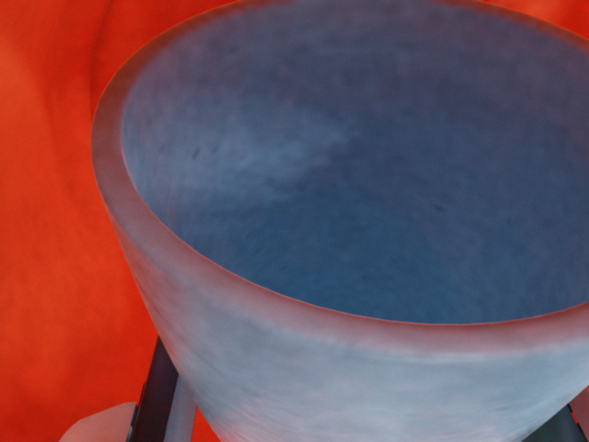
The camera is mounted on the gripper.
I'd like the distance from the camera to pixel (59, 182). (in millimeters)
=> 153 mm, roughly.
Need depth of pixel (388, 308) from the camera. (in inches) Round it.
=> The depth is 6 in.
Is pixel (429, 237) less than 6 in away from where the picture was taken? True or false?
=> True
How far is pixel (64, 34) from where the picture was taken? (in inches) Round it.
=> The depth is 5 in.
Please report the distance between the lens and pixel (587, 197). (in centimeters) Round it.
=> Looks like 8 cm.
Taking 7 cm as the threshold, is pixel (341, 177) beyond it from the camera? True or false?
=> True
